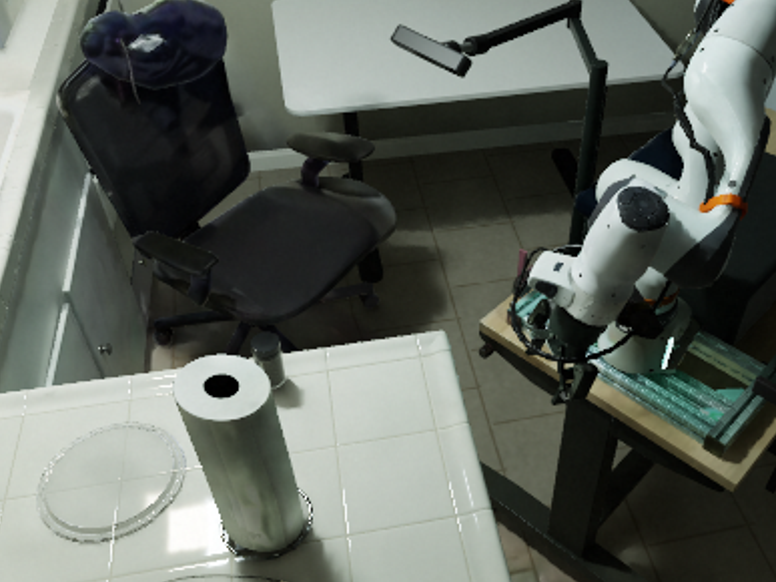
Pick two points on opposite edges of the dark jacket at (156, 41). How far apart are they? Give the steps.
True size ≈ 18.4 cm
Opposite edges: (142, 9), (174, 83)
Apparent size = sqrt((174 - 142)^2 + (83 - 9)^2) = 81 px
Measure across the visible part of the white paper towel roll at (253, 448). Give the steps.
True size ≈ 10.7 cm
Opposite edges: (200, 466), (284, 438)
Apparent size = sqrt((284 - 200)^2 + (466 - 438)^2) = 89 px
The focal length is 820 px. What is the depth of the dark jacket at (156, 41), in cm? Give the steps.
Distance from the camera = focal length * true size / apparent size = 820 * 18.4 / 81 = 186.3 cm
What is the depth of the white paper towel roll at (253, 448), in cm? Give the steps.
Distance from the camera = focal length * true size / apparent size = 820 * 10.7 / 89 = 98.6 cm
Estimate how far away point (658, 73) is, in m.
2.479
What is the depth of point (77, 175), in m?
2.080
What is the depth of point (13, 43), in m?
2.111
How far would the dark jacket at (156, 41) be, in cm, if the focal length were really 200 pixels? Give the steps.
Distance from the camera = focal length * true size / apparent size = 200 * 18.4 / 81 = 45.4 cm
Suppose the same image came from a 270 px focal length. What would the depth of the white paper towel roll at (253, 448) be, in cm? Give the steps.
Distance from the camera = focal length * true size / apparent size = 270 * 10.7 / 89 = 32.5 cm
